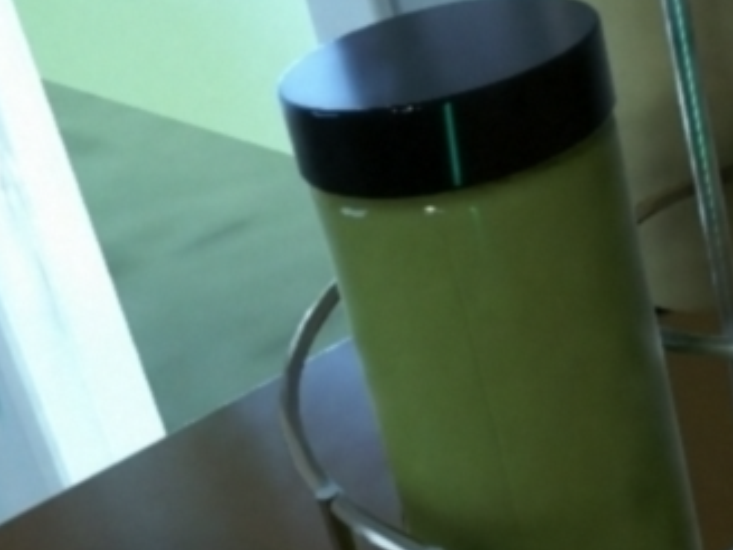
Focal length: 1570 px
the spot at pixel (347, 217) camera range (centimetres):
20.2
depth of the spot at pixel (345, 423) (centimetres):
60.3
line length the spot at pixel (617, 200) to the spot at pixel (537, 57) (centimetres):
2.4
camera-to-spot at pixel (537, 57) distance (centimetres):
19.3
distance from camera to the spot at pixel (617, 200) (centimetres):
20.5
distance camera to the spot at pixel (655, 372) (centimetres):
21.6
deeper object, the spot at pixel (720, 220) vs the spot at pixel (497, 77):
spot at pixel (720, 220)
